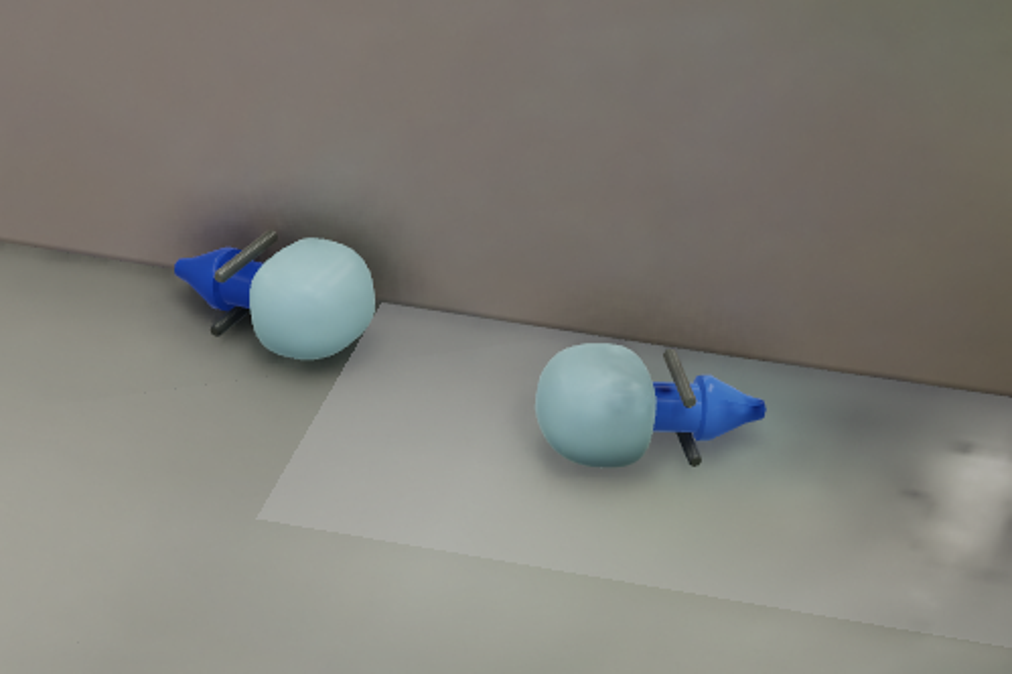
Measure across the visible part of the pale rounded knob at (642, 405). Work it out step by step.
Actual span ≈ 2.4 cm
Endpoints: (535, 405), (764, 405)
Span in the image = 764 − 535 = 229 px
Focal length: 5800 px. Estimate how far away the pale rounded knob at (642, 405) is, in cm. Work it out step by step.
Distance from the camera = focal length × actual span ÷ span in the image = 5800 × 2.4 ÷ 229 = 60.8 cm
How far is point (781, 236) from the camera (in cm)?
60.1
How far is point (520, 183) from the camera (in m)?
0.608
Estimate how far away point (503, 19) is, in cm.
59.9
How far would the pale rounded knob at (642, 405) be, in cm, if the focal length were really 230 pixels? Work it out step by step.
Distance from the camera = focal length × actual span ÷ span in the image = 230 × 2.4 ÷ 229 = 2.4 cm
